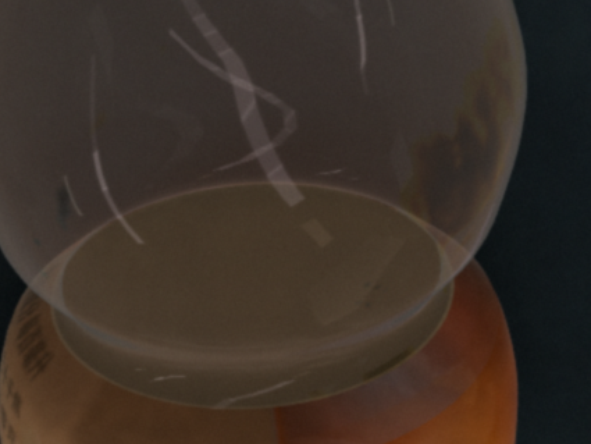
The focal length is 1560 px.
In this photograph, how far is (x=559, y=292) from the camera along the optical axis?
21.6 cm

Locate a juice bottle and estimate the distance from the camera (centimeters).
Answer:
[203,272], 14.2 centimeters

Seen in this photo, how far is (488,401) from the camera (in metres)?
0.17

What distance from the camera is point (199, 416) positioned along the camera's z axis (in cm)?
15.8

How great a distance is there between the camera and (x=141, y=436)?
158mm

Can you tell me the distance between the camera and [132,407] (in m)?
0.16

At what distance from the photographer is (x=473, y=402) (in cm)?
16.6

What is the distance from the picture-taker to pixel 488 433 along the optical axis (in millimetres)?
169
